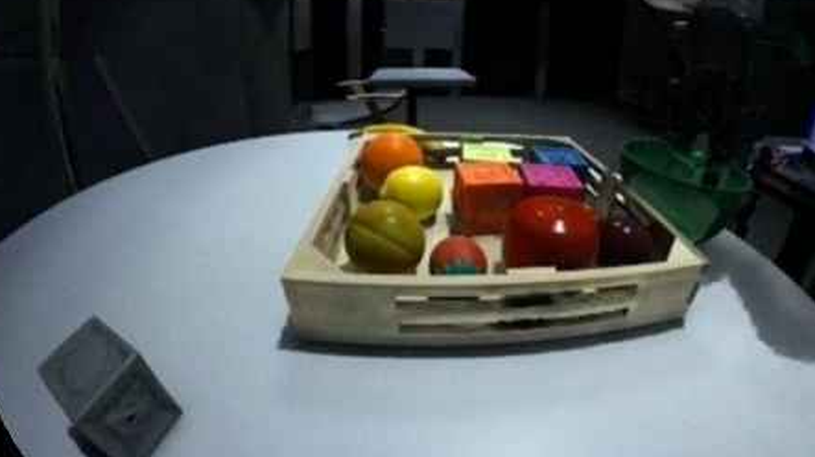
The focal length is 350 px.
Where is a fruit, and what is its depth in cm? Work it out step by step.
Location: (389, 240)
Edge pixels: (345, 237), (425, 237)
Span in the image = 425 - 345 = 80 px
True span: about 5.7 cm
Depth = focal length * true span / span in the image = 350 * 5.7 / 80 = 24.9 cm
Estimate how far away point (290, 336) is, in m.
0.198
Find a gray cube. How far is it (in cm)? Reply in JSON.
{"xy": [109, 380], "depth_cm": 8.4}
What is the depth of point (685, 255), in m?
0.203
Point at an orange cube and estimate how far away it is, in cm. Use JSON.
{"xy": [474, 212], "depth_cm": 31.1}
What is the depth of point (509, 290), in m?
0.185
